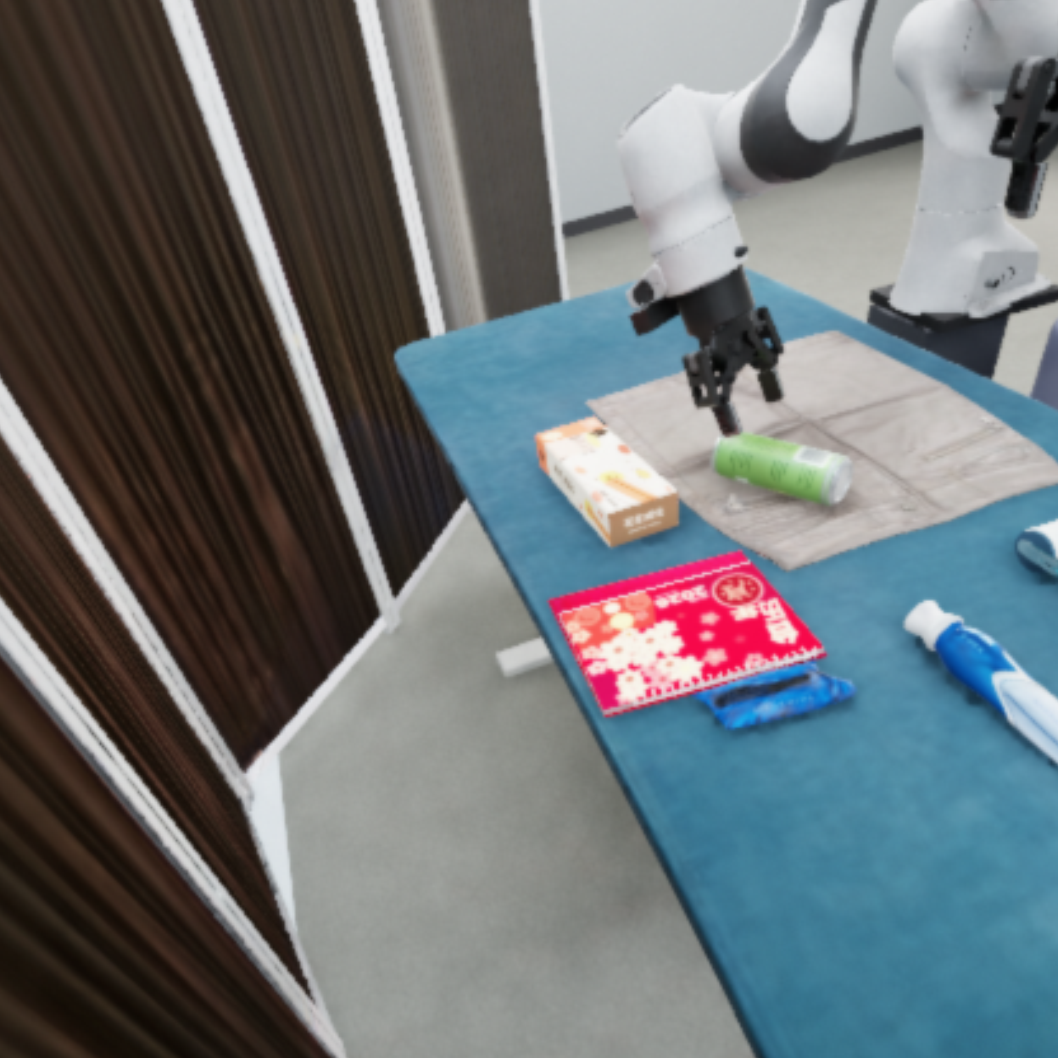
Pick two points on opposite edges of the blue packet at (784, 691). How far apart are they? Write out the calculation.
Actual size ≈ 11.0 cm
Edge pixels: (712, 711), (836, 678)
Size in pixels = sqrt((836 - 712)^2 + (711 - 678)^2) = 128 px
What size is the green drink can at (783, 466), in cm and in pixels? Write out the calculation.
Actual size ≈ 15.4 cm
Edge pixels: (712, 449), (848, 483)
Size in pixels = sqrt((848 - 712)^2 + (483 - 449)^2) = 140 px
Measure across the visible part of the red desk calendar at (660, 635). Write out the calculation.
Actual size ≈ 21.1 cm
Edge pixels: (577, 658), (785, 601)
Size in pixels = sqrt((785 - 577)^2 + (658 - 601)^2) = 216 px
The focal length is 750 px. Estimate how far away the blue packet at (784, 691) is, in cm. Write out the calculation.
Distance = focal length * actual size / size in pixels = 750 * 11.0 / 128 = 64.5 cm
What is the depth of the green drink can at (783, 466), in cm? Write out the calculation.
Distance = focal length * actual size / size in pixels = 750 * 15.4 / 140 = 82.5 cm
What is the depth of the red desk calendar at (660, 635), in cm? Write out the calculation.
Distance = focal length * actual size / size in pixels = 750 * 21.1 / 216 = 73.3 cm
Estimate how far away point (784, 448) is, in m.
0.85
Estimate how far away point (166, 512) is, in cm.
129.6
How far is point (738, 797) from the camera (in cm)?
59.2
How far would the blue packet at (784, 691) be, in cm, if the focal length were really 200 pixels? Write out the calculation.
Distance = focal length * actual size / size in pixels = 200 * 11.0 / 128 = 17.2 cm
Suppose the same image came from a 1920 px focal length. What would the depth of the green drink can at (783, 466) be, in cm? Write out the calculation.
Distance = focal length * actual size / size in pixels = 1920 * 15.4 / 140 = 211.2 cm
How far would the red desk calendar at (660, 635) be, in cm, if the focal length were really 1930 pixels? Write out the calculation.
Distance = focal length * actual size / size in pixels = 1930 * 21.1 / 216 = 188.5 cm
